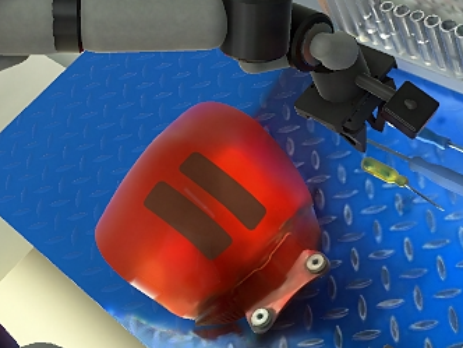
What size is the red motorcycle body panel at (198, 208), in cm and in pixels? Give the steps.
Real span: about 23.0 cm
Edges: (142, 152), (291, 301)
Span in the image = sqrt((291 - 142)^2 + (301 - 152)^2) = 211 px
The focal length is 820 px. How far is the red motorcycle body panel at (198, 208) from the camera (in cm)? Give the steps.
Depth = focal length * real span / span in the image = 820 * 23.0 / 211 = 89.4 cm
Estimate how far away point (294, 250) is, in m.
0.884
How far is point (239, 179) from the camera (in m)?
0.861
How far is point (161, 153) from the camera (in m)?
0.891
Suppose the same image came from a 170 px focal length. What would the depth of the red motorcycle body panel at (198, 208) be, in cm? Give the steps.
Depth = focal length * real span / span in the image = 170 * 23.0 / 211 = 18.5 cm
